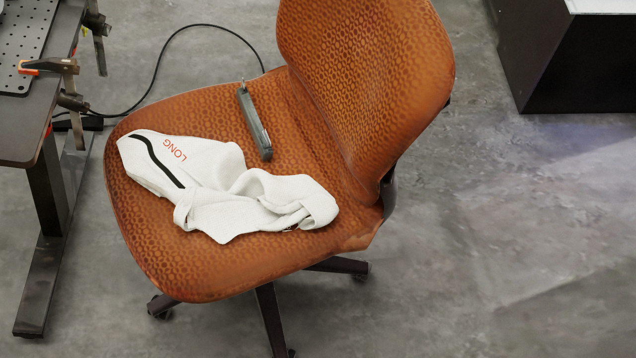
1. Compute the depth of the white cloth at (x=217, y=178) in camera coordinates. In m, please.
1.69 metres
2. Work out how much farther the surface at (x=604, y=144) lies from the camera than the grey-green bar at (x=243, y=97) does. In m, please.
0.81 metres
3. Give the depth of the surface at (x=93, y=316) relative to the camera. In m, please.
2.03 metres
